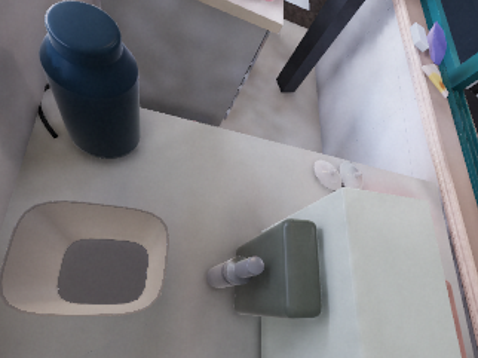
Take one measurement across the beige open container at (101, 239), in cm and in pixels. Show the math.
Physical size: about 14.9 cm
Edges: (83, 202), (83, 316)
Size in pixels = 316 - 202 = 114 px
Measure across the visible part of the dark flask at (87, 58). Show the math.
Physical size: about 29.4 cm
Edges: (78, 1), (104, 158)
Size in pixels = sqrt((104 - 78)^2 + (158 - 1)^2) = 159 px
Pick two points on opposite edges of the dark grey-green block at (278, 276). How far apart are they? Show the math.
Physical size: about 14.9 cm
Edges: (278, 223), (278, 317)
Size in pixels = 317 - 223 = 94 px
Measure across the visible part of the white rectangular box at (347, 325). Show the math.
Physical size: about 37.0 cm
Edges: (261, 344), (449, 304)
Size in pixels = sqrt((449 - 261)^2 + (344 - 304)^2) = 192 px
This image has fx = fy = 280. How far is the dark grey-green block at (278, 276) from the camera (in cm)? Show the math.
Distance from the camera = focal length * physical size / size in pixels = 280 * 14.9 / 94 = 44.4 cm
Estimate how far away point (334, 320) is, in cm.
41.9
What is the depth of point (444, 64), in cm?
129.2
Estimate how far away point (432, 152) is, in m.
1.135
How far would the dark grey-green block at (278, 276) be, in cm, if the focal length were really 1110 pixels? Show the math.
Distance from the camera = focal length * physical size / size in pixels = 1110 * 14.9 / 94 = 175.9 cm
